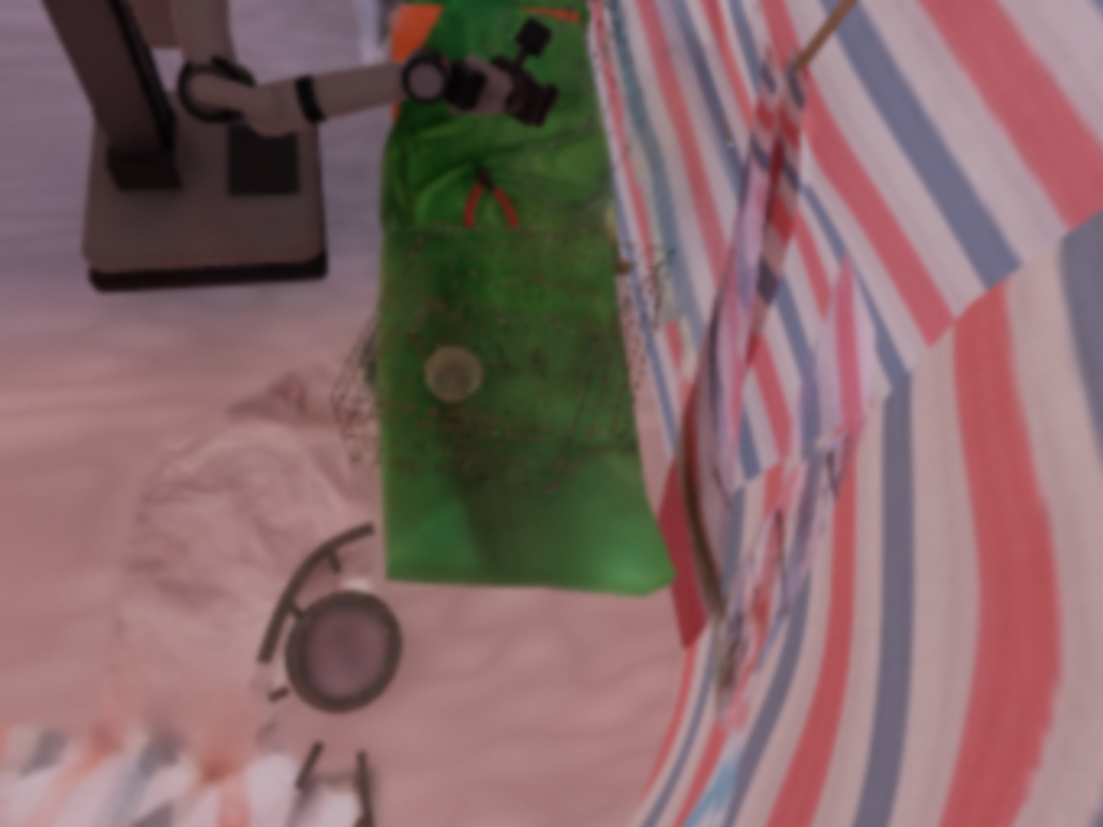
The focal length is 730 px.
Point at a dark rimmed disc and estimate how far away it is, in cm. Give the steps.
Location: (326, 669)
Endpoints: (263, 643), (388, 609)
Apparent span = √((388 - 263)² + (643 - 609)²) = 130 px
Real span ≈ 22.8 cm
Distance from the camera = focal length × real span / apparent span = 730 × 22.8 / 130 = 128.0 cm
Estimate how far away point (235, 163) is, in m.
1.632
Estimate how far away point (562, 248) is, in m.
1.405
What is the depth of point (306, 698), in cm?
129.4
